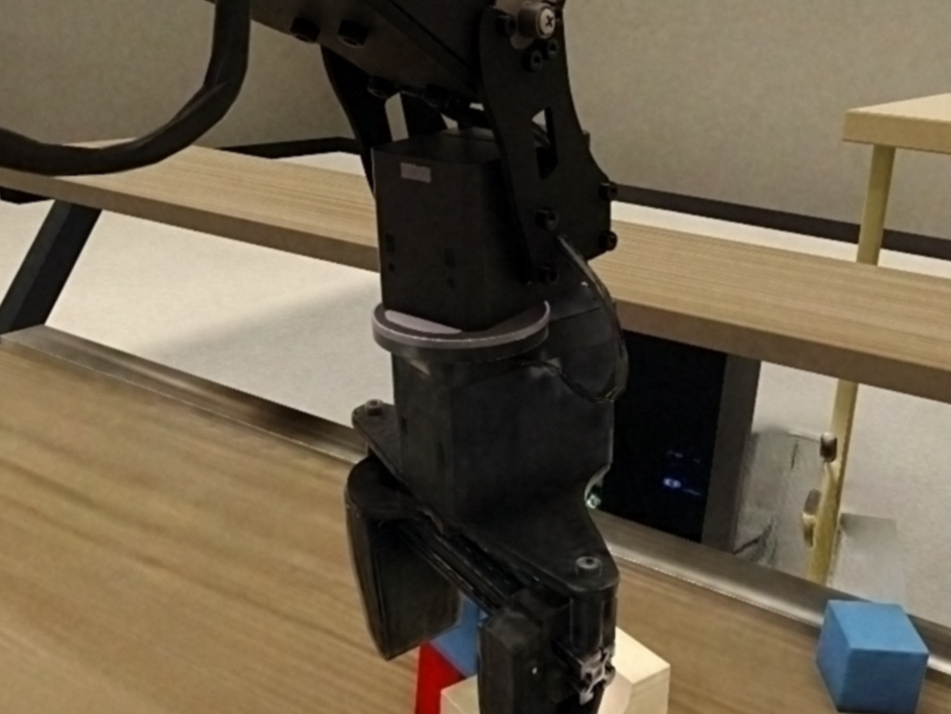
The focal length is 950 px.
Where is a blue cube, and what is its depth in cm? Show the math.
Pixel: (892, 658)
Edges: (816, 654), (927, 662)
Span in pixels = sqrt((927 - 816)^2 + (662 - 654)^2) = 111 px
True span ≈ 4.4 cm
Depth = focal length * true span / span in pixels = 950 * 4.4 / 111 = 37.7 cm
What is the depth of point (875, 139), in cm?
105.6
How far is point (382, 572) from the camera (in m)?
0.252
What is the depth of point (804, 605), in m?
0.406
